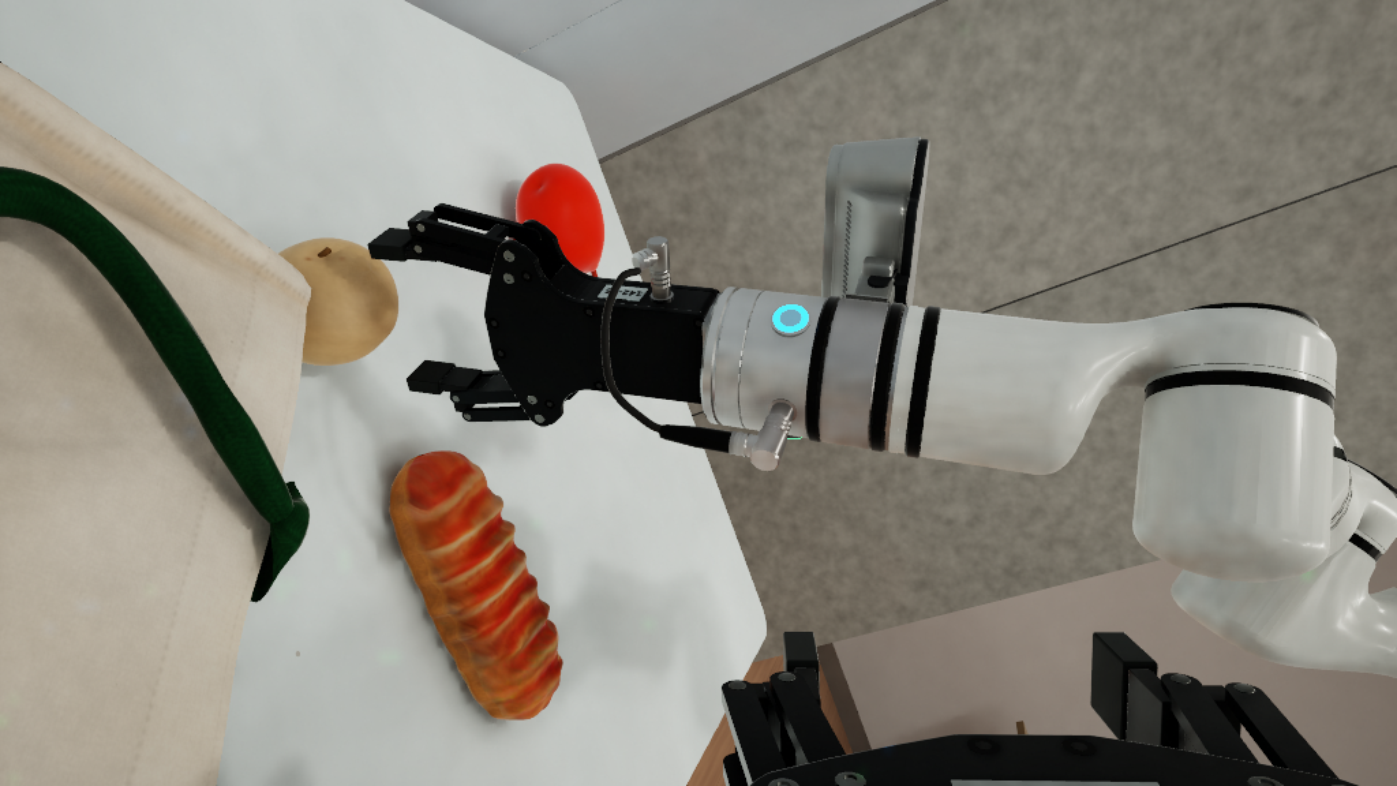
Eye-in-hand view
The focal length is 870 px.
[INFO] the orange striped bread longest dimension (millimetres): 144
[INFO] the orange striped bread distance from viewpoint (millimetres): 422
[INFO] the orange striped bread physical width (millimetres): 56
